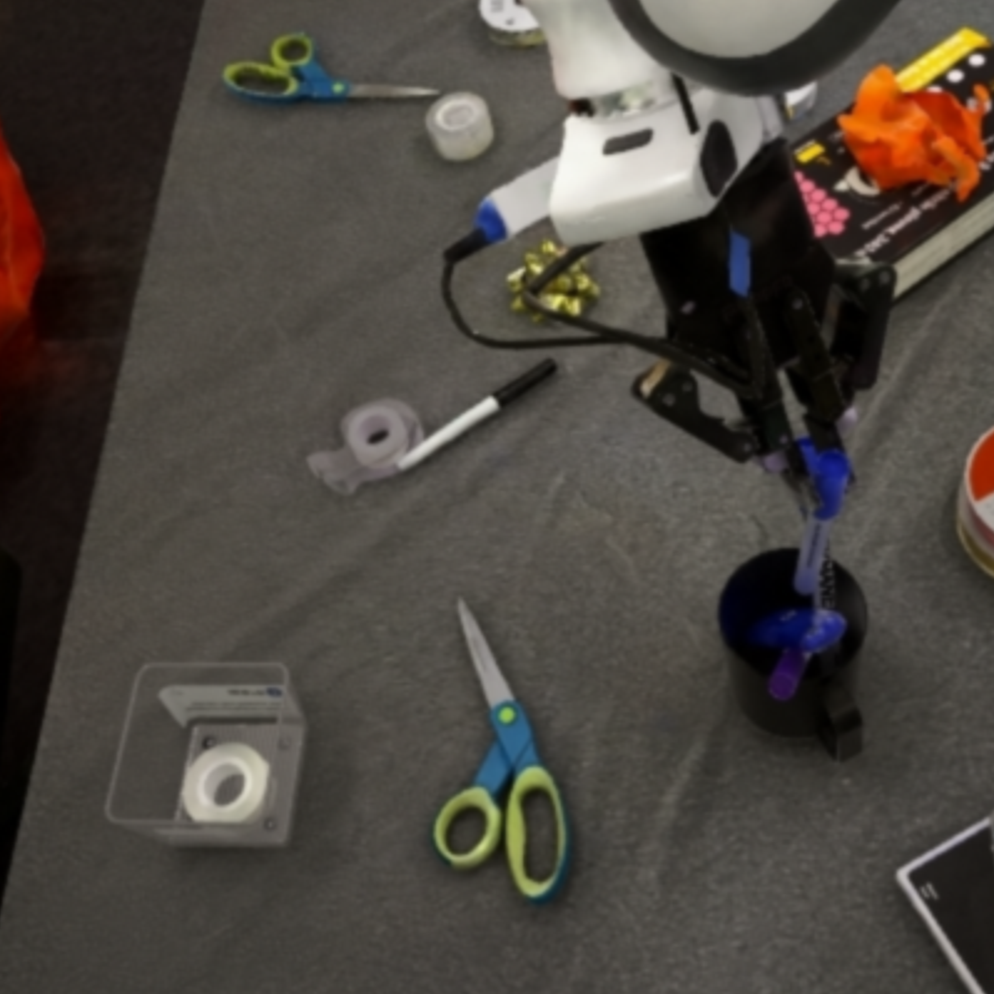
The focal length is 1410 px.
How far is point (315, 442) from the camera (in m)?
1.051
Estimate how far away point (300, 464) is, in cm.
104.1
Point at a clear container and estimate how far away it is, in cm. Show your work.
Position in the image: (245, 701)
Edge pixels: (117, 754), (303, 754)
Span in the image = 303 - 117 = 186 px
Real span ≈ 11.3 cm
Depth = focal length · real span / span in the image = 1410 · 11.3 / 186 = 85.7 cm
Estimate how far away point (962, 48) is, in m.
1.077
